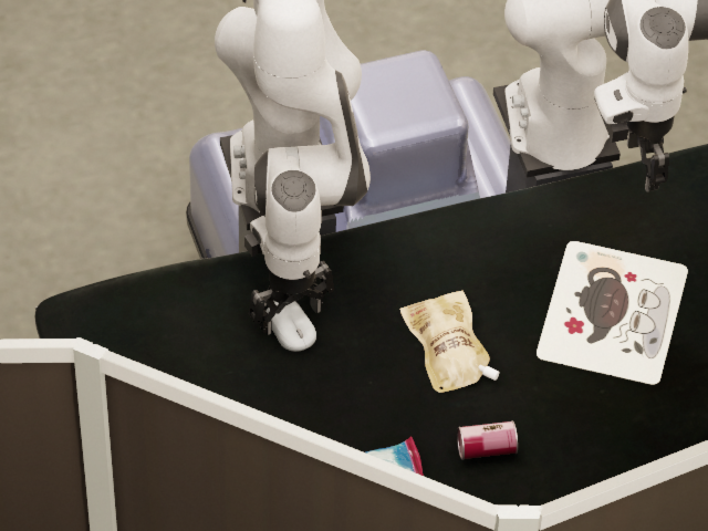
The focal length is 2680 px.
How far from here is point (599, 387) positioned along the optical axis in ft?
14.375

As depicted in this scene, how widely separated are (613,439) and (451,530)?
4.226ft

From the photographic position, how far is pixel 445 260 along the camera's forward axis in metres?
4.542

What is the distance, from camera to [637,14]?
13.276ft

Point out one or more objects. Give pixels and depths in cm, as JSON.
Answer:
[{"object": "beige spouted pouch", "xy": [441, 339], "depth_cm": 440.9}, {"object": "pink can", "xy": [472, 445], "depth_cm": 424.9}]

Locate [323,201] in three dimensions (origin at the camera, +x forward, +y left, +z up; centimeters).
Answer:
(426.0, 4.8, 10.1)

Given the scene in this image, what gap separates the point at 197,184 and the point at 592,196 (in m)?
0.886

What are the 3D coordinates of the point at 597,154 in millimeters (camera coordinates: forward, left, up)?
(4678, -425, 194)

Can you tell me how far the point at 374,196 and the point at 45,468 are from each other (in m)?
1.545

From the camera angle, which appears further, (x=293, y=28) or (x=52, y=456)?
(x=293, y=28)

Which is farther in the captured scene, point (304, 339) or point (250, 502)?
point (304, 339)

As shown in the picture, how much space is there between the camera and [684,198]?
4642mm

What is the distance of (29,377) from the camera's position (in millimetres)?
3179

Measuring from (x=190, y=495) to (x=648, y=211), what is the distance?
5.156 feet

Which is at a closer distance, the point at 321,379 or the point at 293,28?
the point at 293,28

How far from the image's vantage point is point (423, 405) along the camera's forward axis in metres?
4.350

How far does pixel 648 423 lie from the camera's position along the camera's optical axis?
4339 mm

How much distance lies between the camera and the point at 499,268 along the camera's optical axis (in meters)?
4.534
